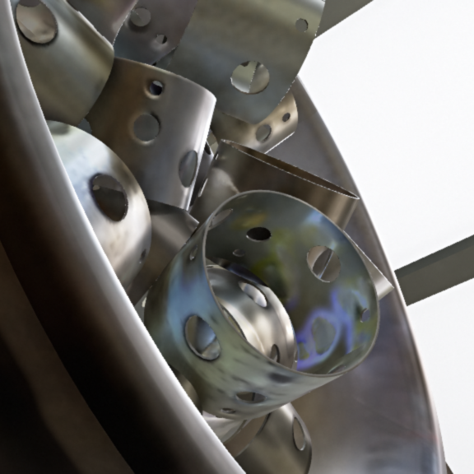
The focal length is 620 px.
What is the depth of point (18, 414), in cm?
24.2
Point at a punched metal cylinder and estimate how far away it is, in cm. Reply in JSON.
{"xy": [306, 304], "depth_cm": 37.4}
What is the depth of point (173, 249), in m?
0.356
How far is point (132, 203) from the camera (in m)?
0.292
